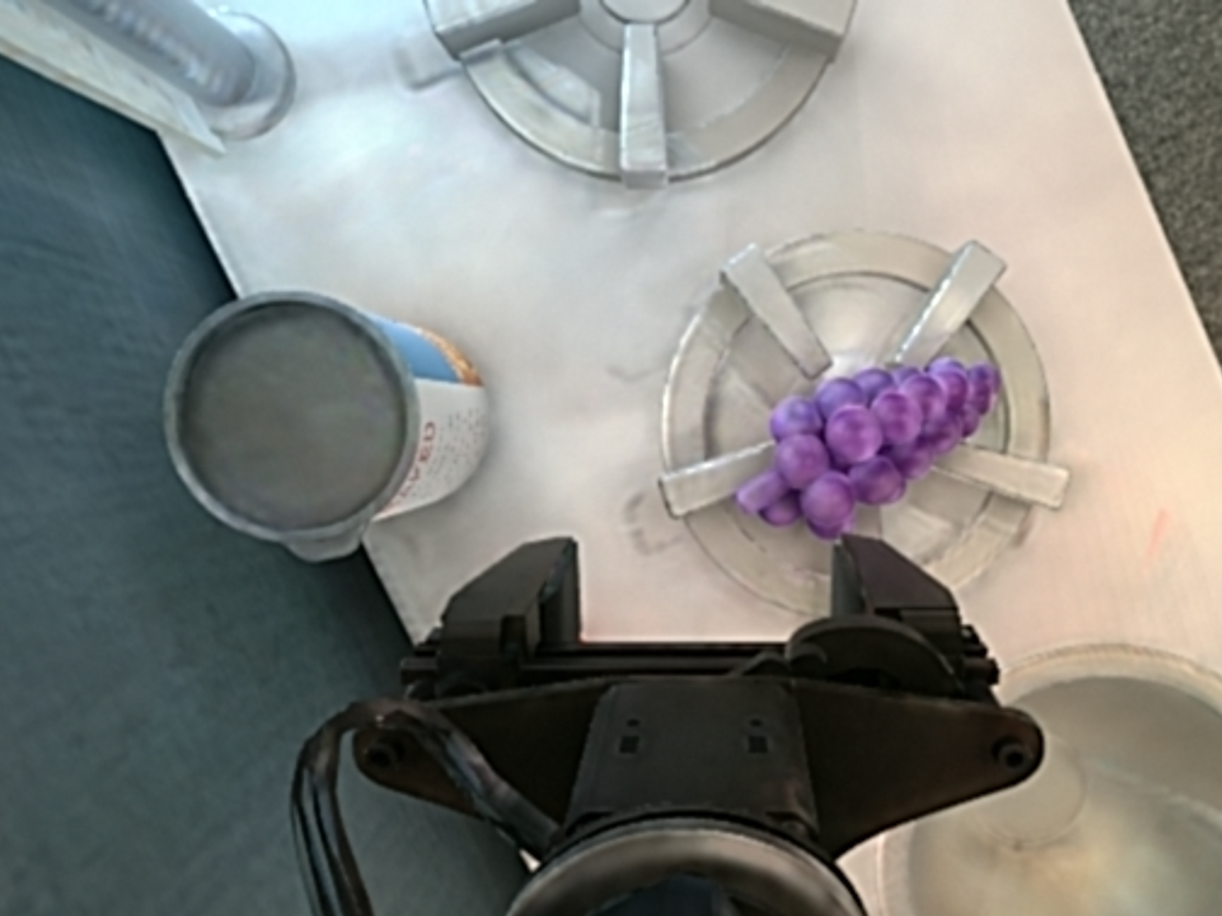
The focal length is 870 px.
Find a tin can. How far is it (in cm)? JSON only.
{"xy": [380, 416], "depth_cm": 22.1}
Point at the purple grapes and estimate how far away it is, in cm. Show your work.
Pixel: (861, 462)
Endpoints: (742, 512), (980, 362)
Size in pixels = √((980 - 742)² + (512 - 362)²) = 281 px
Actual size ≈ 9.0 cm
Depth = focal length · actual size / size in pixels = 870 · 9.0 / 281 = 27.9 cm
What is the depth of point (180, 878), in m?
0.20
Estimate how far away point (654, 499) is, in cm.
29.9
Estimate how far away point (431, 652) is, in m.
0.15
